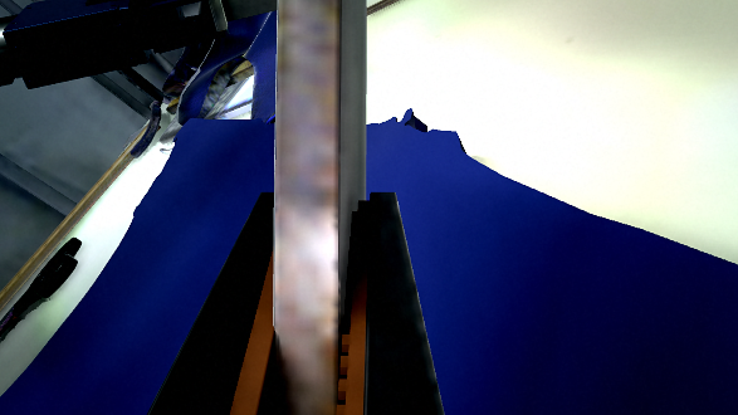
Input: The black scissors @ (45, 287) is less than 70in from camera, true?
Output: Yes.
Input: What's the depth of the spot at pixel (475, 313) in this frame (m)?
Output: 0.289m.
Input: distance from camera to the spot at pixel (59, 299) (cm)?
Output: 77.2cm.
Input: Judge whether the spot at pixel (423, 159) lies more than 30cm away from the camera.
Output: Yes.
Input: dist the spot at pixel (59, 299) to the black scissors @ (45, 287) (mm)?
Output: 37mm.
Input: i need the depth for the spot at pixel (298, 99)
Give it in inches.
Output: 3.3in.
